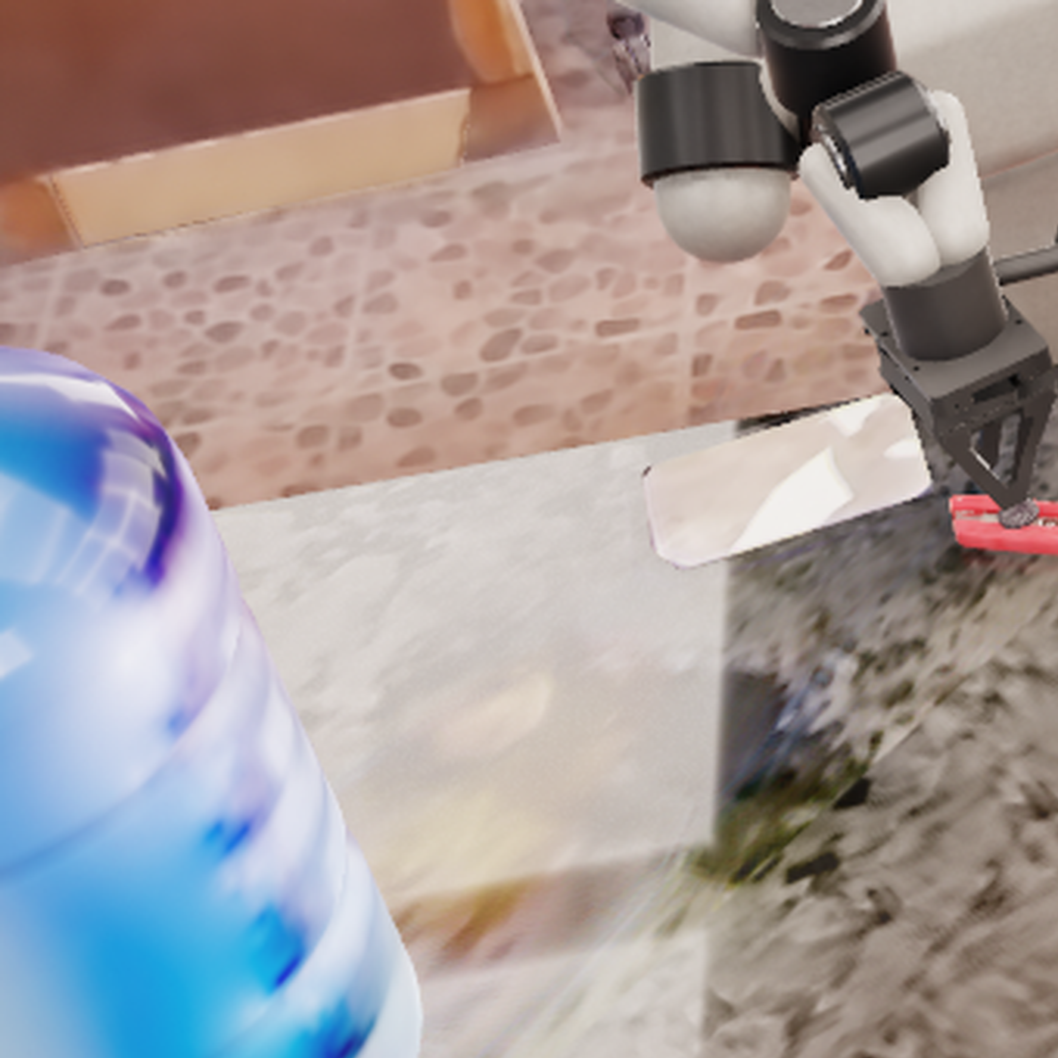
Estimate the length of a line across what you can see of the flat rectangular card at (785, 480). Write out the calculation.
Actual size ~ 15.2 cm
Endpoints: (647, 524), (917, 440)
Size in the image = sqrt((917 - 647)**2 + (524 - 440)**2) = 283 px
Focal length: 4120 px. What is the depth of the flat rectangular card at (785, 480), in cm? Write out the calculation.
Depth = focal length * actual size / size in the image = 4120 * 15.2 / 283 = 221.3 cm
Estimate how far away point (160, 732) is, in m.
1.694
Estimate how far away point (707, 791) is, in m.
2.034
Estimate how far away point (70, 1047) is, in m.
1.731
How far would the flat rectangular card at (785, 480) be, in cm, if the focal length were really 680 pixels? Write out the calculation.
Depth = focal length * actual size / size in the image = 680 * 15.2 / 283 = 36.5 cm
